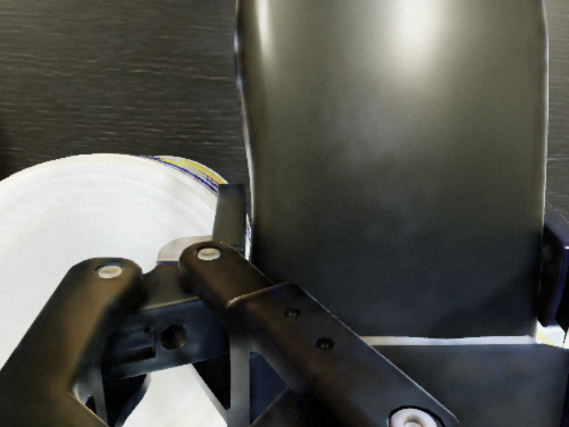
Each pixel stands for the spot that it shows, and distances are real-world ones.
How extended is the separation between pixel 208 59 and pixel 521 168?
0.283 meters

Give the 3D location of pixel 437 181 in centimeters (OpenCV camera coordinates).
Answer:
(3.3, -0.7, 13.1)

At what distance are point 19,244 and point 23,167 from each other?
217 millimetres

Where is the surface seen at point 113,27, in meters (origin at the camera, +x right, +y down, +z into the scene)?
(-0.109, -0.118, 0.376)

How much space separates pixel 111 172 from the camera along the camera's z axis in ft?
0.590

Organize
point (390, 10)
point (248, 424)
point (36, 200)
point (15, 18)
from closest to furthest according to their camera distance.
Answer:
point (248, 424) < point (390, 10) < point (36, 200) < point (15, 18)

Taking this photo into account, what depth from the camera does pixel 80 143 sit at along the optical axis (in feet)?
1.247

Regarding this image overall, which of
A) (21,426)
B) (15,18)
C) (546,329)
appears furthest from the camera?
(15,18)

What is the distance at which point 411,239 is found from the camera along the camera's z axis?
13.2 cm

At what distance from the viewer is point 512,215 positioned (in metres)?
0.135

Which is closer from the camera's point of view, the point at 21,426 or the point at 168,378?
the point at 21,426

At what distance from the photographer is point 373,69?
0.127 metres

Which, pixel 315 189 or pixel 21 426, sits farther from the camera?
pixel 315 189

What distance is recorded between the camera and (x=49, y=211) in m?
0.183

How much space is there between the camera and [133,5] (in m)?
0.375

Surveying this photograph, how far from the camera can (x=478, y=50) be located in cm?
13.0

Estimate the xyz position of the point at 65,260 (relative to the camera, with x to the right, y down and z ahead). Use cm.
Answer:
(-6.8, 1.5, 18.4)

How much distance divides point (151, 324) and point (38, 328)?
0.074 ft

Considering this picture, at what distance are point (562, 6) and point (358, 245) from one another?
34.9 centimetres

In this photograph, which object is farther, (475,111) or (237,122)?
(237,122)

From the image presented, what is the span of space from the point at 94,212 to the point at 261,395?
0.104 m

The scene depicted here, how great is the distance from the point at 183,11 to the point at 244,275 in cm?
30.8

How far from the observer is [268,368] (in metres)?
0.100
